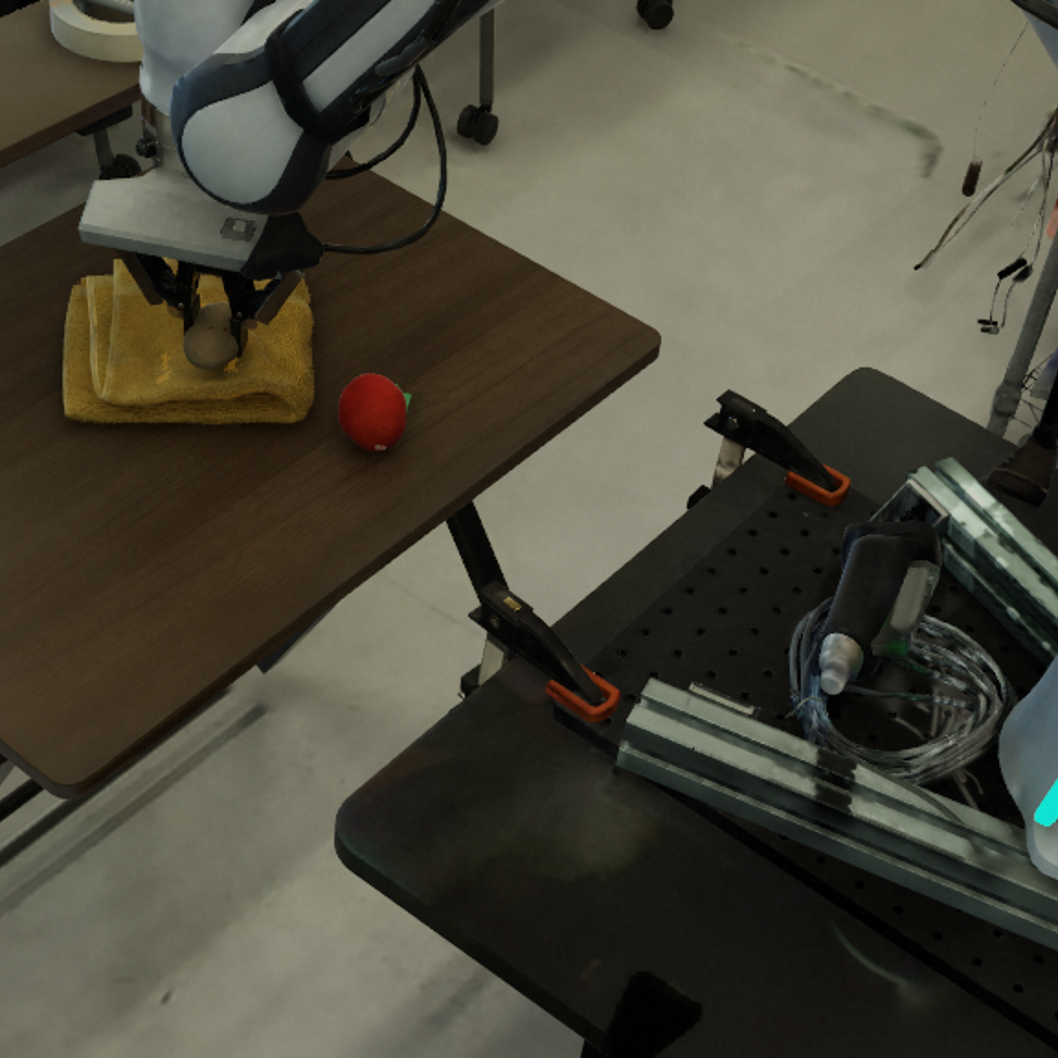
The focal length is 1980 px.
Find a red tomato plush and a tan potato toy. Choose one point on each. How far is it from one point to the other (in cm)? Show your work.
Red tomato plush: at (373, 397), depth ≈ 141.4 cm
Tan potato toy: at (212, 326), depth ≈ 142.2 cm
Offset across the image ≈ 12.8 cm
Depth offset = 142.2 − 141.4 = 0.8 cm
Distance = √(offset across the image² + depth offset²) = √(12.8² + 0.8²) = 12.8 cm
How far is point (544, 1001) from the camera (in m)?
1.05
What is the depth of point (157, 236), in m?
1.25
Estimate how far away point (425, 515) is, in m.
1.40
